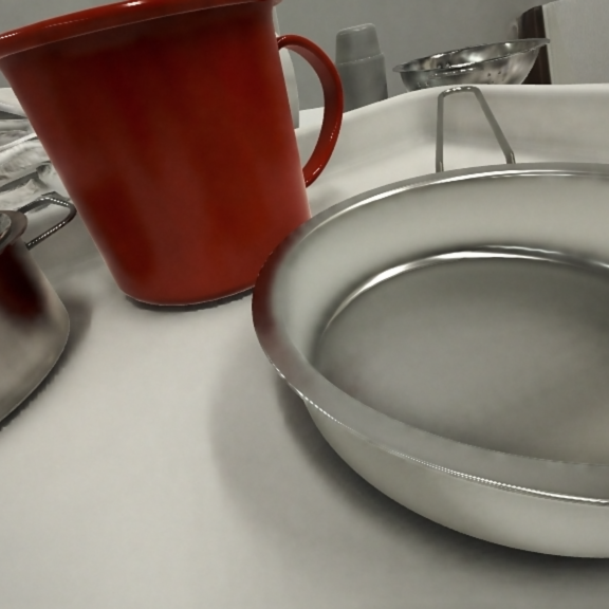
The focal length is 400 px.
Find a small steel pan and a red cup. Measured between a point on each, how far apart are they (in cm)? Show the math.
Small steel pan: pixel (500, 331), depth: about 9.5 cm
Red cup: pixel (178, 152), depth: about 10.6 cm
Offset across the image: about 9.3 cm
Depth offset = 10.6 - 9.5 = 1.1 cm
Total distance = sqrt(offset across the image^2 + depth offset^2) = sqrt(9.3^2 + 1.1^2) = 9.4 cm
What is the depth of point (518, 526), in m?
0.05
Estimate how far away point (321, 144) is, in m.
0.17
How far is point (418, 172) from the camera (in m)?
0.20
